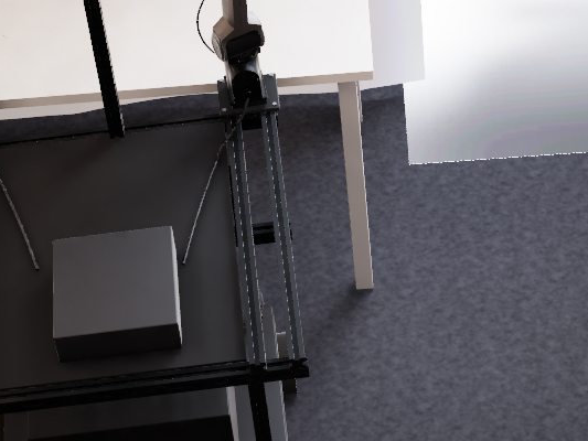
Query: Tell me if the point at (x=408, y=169) is beyond 10 m from the camera. Return a boolean.
Result: false
Query: Which has the larger distance to the camera, the grey box near (x=98, y=293) or the point at (x=568, y=183)?
Result: My answer is the point at (x=568, y=183).
Query: Q: distance between the grey box near (x=98, y=293) and the point at (x=27, y=256)?
Result: About 0.25 m, straight-line.
Query: please estimate depth for the point at (x=311, y=260)
Result: Around 5.02 m.
